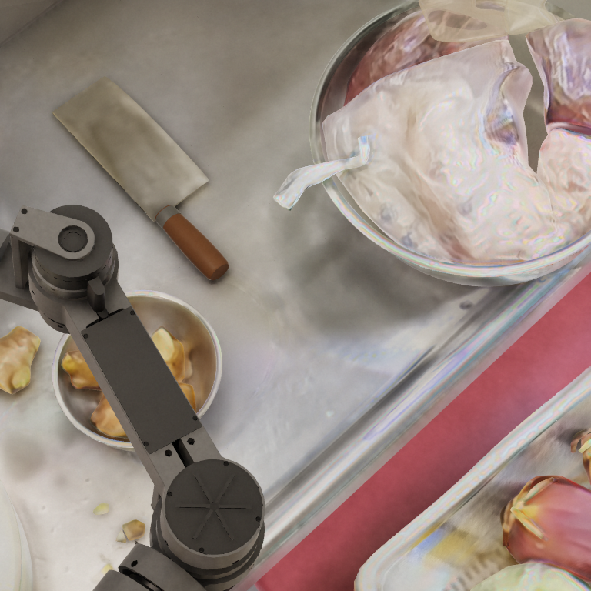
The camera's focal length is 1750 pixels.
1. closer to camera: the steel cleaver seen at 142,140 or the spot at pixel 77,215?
Pretty sure it's the spot at pixel 77,215.
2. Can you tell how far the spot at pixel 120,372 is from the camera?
Somewhere near 1.45 m.
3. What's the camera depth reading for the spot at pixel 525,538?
Roughly 1.95 m from the viewpoint.
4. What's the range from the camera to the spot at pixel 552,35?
I'd say 1.84 m.
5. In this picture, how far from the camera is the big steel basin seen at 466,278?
That's 1.82 m.
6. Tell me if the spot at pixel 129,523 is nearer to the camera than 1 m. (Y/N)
N
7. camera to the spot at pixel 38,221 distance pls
Close to 1.44 m.
